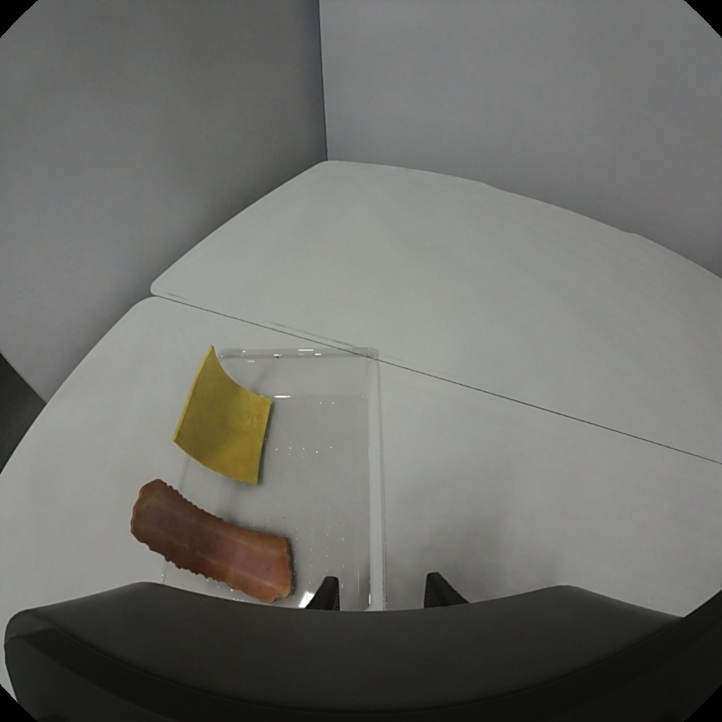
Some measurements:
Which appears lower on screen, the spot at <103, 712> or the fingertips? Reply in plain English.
In the picture, the spot at <103, 712> appears lower than the fingertips.
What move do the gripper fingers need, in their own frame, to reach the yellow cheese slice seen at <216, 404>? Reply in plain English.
12 cm to the left, 7 cm up and 11 cm forward, relative to the hand.
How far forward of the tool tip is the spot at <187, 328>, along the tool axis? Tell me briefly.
Something like 23 cm.
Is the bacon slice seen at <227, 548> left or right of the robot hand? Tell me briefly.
The bacon slice seen at <227, 548>? left.
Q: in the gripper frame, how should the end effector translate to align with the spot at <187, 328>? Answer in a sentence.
Correction is 22 cm to the left and 15 cm up.
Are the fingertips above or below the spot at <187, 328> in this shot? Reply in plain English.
In the shot, the fingertips are below the spot at <187, 328>.
